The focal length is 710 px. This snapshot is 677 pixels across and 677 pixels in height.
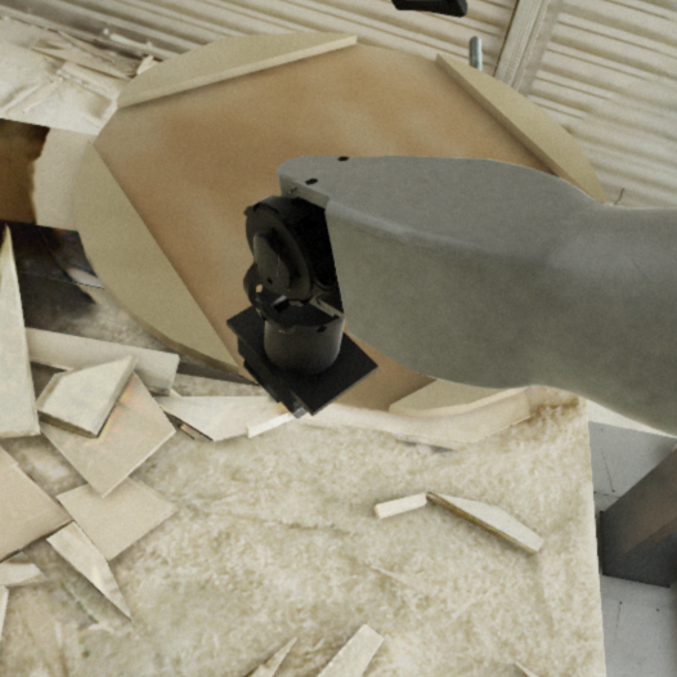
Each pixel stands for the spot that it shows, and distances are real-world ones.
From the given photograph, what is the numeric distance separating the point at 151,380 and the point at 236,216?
9.31 inches

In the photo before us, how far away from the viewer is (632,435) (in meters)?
1.401

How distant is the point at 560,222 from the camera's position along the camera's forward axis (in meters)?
0.328

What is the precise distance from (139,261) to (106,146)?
0.645 ft

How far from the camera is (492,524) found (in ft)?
2.023

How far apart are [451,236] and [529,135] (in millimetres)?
664

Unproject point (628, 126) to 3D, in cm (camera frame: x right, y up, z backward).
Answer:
(78.0, 56.8, -191.7)

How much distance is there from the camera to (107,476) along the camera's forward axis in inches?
23.76

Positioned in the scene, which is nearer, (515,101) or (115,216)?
(115,216)

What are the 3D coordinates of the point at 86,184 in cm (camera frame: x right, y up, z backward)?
(-27.4, 16.7, -78.5)

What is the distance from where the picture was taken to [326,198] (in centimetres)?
38.3

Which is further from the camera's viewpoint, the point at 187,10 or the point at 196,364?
the point at 187,10

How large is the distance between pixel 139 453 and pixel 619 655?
0.937 metres

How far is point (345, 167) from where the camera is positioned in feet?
1.321

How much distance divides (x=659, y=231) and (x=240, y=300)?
0.495 m

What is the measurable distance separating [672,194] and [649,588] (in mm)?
1244

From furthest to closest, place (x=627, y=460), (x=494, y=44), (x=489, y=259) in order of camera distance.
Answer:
(x=494, y=44)
(x=627, y=460)
(x=489, y=259)

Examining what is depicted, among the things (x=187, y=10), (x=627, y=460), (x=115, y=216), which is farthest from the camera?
(x=187, y=10)

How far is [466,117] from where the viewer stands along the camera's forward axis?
95.3 centimetres

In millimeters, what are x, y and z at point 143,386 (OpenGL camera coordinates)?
(-175, -43, -641)

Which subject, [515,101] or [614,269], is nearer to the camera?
[614,269]

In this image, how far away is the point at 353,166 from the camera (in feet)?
1.320

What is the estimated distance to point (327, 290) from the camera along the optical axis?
41.4 centimetres
